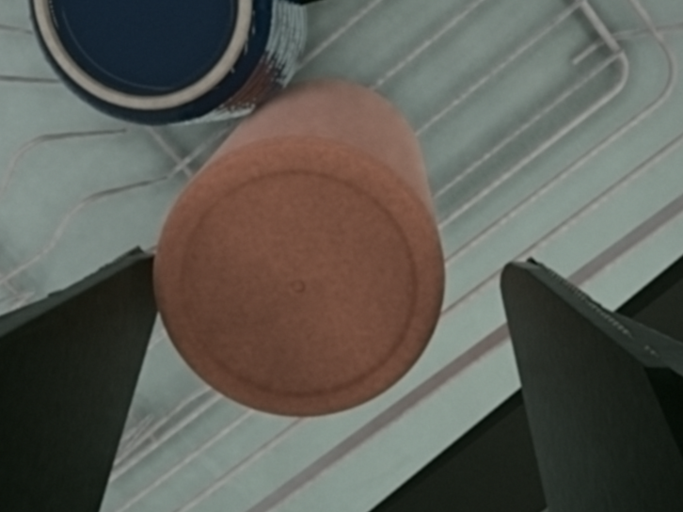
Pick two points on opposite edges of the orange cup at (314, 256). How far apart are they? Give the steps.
True size: about 6.3 cm
Opposite edges: (206, 162), (424, 352)
Apparent size = sqrt((424 - 206)^2 + (352 - 162)^2) = 289 px
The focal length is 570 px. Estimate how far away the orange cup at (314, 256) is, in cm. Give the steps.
Depth = focal length * true size / apparent size = 570 * 6.3 / 289 = 12.4 cm
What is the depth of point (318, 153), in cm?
12.0
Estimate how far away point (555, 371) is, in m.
0.11
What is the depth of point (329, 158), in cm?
12.0
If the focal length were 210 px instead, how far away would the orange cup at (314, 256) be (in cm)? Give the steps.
Depth = focal length * true size / apparent size = 210 * 6.3 / 289 = 4.6 cm
